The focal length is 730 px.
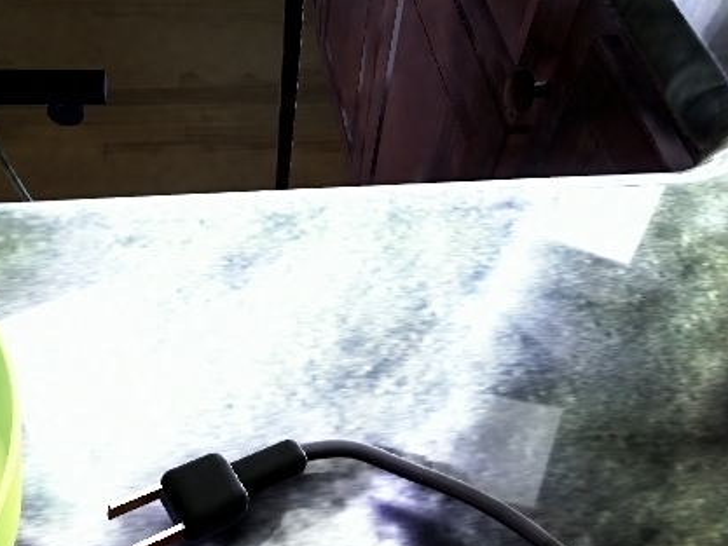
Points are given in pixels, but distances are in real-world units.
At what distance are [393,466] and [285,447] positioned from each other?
1.19 inches

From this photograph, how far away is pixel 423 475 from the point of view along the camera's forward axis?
19.6cm

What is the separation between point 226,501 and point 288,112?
0.694ft

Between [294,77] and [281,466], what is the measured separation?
0.190 m

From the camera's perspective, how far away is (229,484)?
0.179 meters

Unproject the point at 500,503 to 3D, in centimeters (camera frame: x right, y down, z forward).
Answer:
(3.6, 6.1, 19.0)

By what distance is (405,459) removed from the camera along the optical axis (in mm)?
200

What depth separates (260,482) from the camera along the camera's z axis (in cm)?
18.6

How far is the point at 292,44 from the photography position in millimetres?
307

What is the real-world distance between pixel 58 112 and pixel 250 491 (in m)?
1.536

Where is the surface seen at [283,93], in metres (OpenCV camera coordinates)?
(-0.036, -0.079, 0.333)

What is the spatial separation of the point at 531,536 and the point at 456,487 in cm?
2.3

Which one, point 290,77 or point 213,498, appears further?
point 290,77

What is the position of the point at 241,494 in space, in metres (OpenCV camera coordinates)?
(-0.031, 0.055, 0.179)

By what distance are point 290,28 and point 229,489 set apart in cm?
19.4

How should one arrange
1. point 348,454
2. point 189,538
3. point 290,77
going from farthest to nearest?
point 290,77
point 348,454
point 189,538

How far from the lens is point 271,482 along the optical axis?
188mm

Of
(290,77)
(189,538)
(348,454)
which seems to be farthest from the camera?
(290,77)

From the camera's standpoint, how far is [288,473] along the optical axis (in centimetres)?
19.1

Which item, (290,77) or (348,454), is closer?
(348,454)

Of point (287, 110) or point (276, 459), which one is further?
point (287, 110)

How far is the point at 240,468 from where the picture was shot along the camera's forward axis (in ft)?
0.609

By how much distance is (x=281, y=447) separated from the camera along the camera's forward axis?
0.194 m
